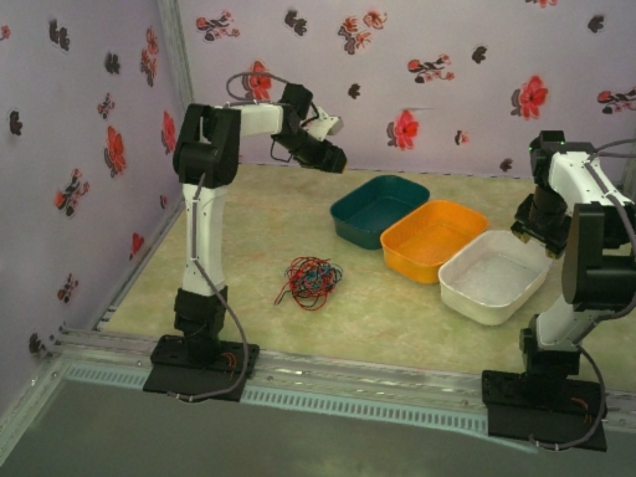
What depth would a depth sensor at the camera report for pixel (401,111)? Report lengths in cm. 163
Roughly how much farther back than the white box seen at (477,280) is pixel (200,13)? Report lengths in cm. 28
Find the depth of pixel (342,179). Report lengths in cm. 167
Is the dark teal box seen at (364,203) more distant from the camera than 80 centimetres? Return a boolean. True
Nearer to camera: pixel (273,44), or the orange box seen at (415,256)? orange box seen at (415,256)
